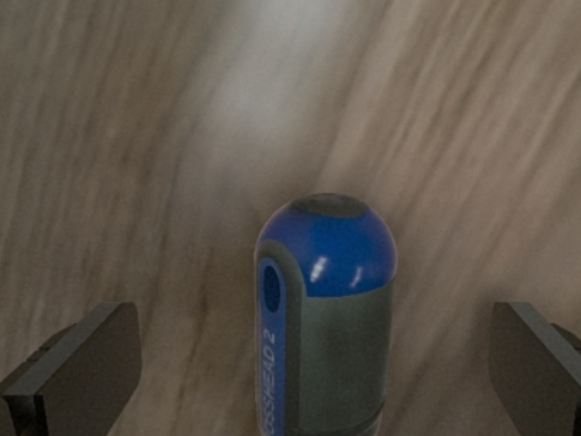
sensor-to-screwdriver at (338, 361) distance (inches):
4.0
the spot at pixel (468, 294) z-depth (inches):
5.1
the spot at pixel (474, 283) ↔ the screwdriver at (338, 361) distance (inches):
2.0
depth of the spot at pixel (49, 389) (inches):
3.1
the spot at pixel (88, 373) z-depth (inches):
3.6
